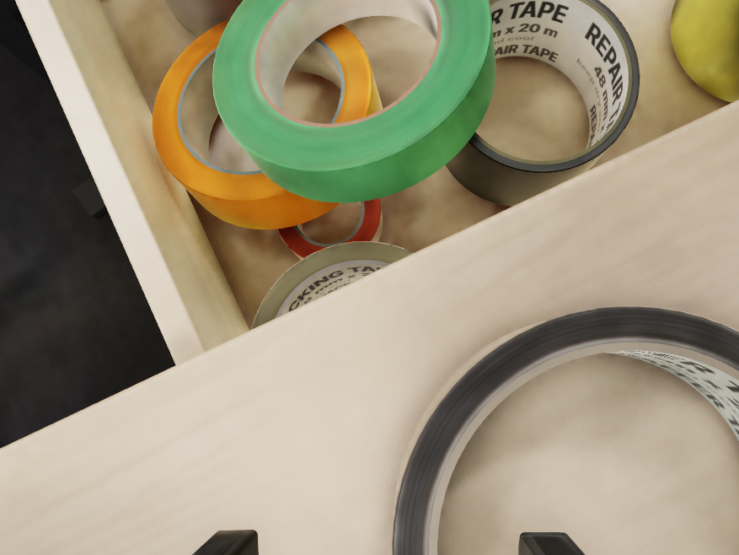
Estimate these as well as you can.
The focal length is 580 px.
est. distance the green tape roll at (281, 35) to the surface at (720, 373) ... 225 millimeters
the green tape roll at (281, 35) observed depth ... 264 millimeters
the surface at (137, 225) ↔ the surface at (599, 352) distance ... 176 millimeters
camera-to-surface at (720, 373) distance ... 108 millimeters
camera range to the surface at (690, 16) ... 290 millimeters
distance camera to the surface at (207, 56) ... 292 millimeters
